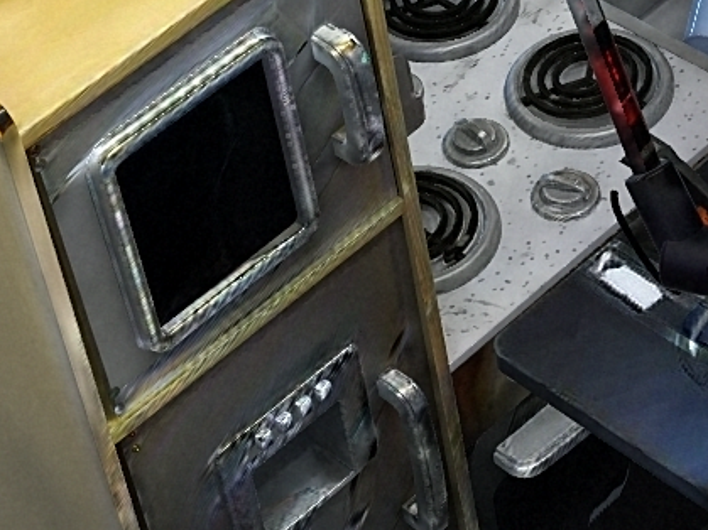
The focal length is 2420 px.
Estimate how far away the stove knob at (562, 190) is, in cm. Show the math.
Physical span ≈ 3.8 cm
Endpoints: (541, 190), (591, 190)
Span in pixels = 591 − 541 = 50 px
Depth = focal length × physical span / span in pixels = 2420 × 3.8 / 50 = 183.9 cm
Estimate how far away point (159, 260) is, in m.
1.48
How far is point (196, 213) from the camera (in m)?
1.49
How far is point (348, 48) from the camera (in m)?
1.49
